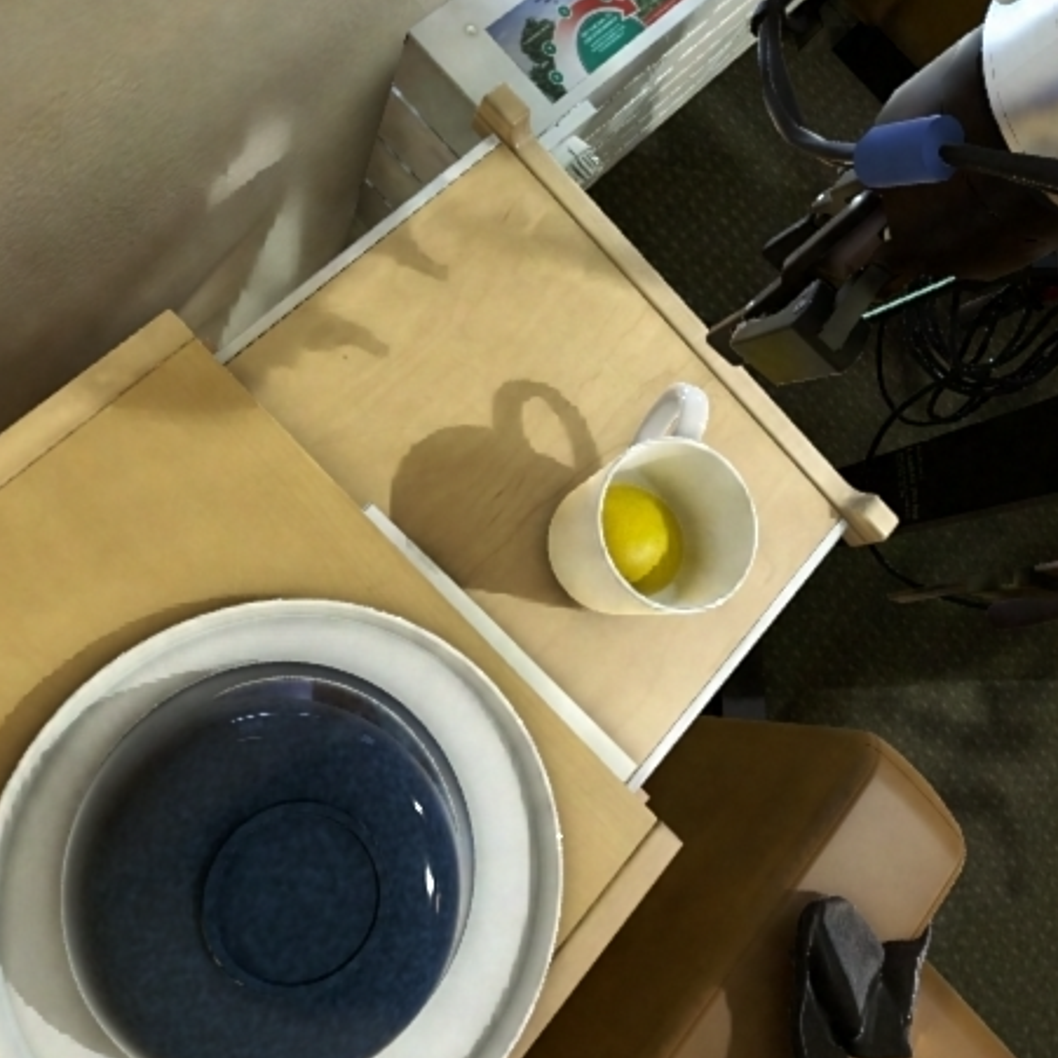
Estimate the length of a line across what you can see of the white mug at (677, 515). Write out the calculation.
Actual size ≈ 11.2 cm
Opposite edges: (591, 609), (727, 461)
Size in the image = √((727 − 591)² + (609 − 461)²) = 201 px
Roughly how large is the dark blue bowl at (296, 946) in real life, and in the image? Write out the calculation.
Actual size ≈ 17.1 cm
Opposite edges: (123, 736), (410, 1023)
Size in the image = √((410 − 123)² + (1023 − 736)²) = 406 px
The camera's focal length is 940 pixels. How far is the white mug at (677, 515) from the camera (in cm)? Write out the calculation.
Depth = focal length × actual size ÷ size in the image = 940 × 11.2 ÷ 201 = 52.4 cm
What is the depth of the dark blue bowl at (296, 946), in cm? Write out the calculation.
Depth = focal length × actual size ÷ size in the image = 940 × 17.1 ÷ 406 = 39.6 cm
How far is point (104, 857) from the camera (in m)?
0.37
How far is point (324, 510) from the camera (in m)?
0.49
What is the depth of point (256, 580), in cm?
46.9
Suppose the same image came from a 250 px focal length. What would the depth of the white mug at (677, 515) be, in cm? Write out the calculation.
Depth = focal length × actual size ÷ size in the image = 250 × 11.2 ÷ 201 = 13.9 cm
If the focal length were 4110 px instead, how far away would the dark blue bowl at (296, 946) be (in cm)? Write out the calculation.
Depth = focal length × actual size ÷ size in the image = 4110 × 17.1 ÷ 406 = 173.1 cm
